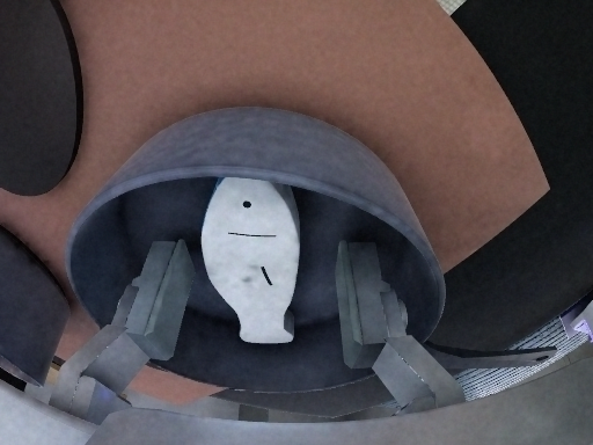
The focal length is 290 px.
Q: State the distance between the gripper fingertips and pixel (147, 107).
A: 62 mm
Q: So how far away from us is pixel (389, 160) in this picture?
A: 89 mm
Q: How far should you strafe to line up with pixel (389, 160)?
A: 42 mm to the right
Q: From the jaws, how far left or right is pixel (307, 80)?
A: 15 mm to the right
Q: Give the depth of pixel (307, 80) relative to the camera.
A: 73 mm
